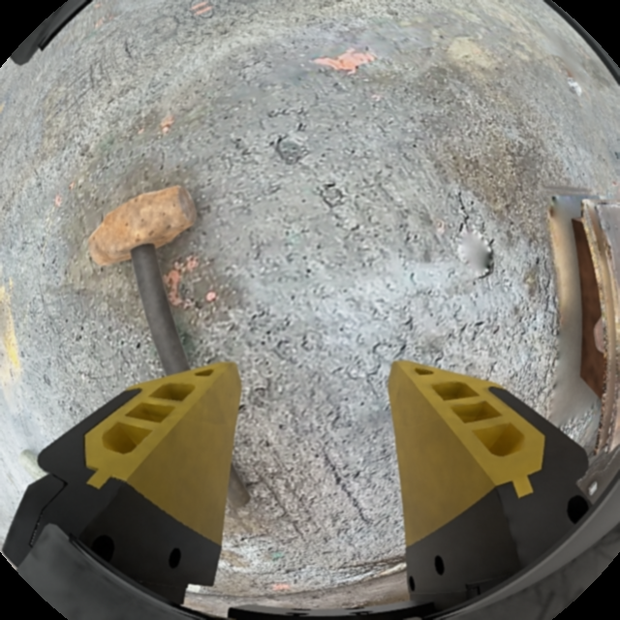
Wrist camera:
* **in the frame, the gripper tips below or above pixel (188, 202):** below
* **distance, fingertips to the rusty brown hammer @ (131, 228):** 18.3 cm
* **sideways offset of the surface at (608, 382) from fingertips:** 29.6 cm to the right
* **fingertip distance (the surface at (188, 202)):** 17.3 cm
